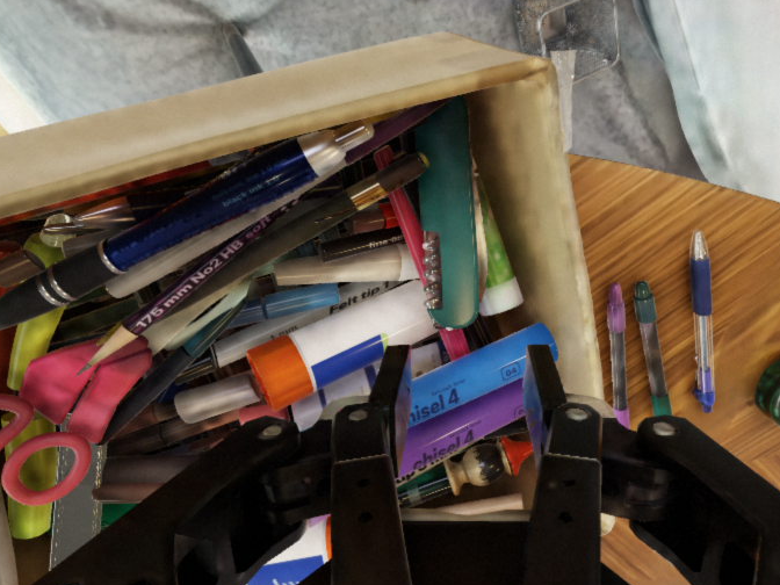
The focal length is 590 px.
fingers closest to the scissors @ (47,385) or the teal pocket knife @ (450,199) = teal pocket knife
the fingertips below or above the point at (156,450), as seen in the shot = above
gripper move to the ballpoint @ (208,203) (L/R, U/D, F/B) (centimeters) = left 7.8, up 5.0, forward 1.2
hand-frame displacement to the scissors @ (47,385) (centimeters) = left 14.9, down 1.7, forward 2.1
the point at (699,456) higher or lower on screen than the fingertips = lower
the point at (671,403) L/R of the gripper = right
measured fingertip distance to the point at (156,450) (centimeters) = 16.7
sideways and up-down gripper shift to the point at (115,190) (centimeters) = left 11.2, up 5.3
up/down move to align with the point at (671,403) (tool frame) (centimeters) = down 12.0
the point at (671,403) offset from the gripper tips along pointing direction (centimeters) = 17.9
